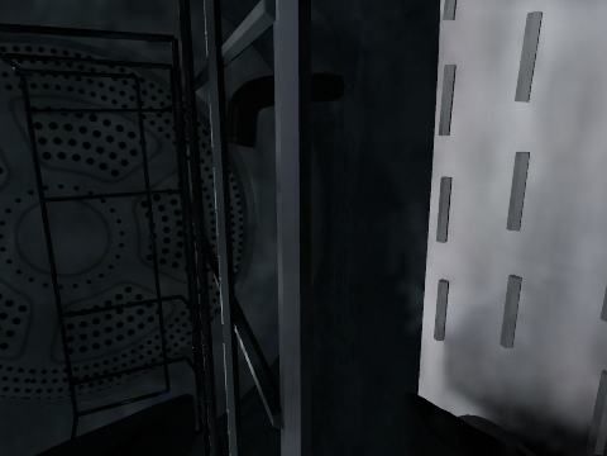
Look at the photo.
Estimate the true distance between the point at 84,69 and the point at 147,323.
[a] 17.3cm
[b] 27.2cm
b
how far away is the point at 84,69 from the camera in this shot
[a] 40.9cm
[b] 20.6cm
a
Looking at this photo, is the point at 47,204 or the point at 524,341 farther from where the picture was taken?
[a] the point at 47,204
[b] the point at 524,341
a
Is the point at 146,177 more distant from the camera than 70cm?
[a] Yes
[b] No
b
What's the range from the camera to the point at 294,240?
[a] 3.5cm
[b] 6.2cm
b
